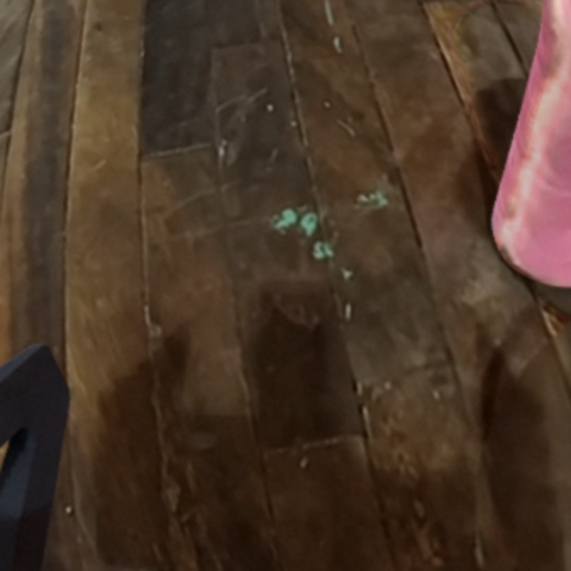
Can you tell how far the point at 468,231 is from the camera? [m] Answer in JSON.
=> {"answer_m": 0.243}
Please tell me the depth of the point at 256,205 as seen from the camera. [m] Answer in JSON.
=> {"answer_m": 0.265}
Relative to the point at 504,153, how far back does the point at 88,19 sit? [m] Answer in JSON.
=> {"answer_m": 0.088}
the point at 255,358 vs the point at 302,551, which is further away
Answer in JSON.
=> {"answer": "point at 255,358"}
What distance is the point at 270,43 from the camera at? [m] Answer in JSON.
=> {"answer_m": 0.308}
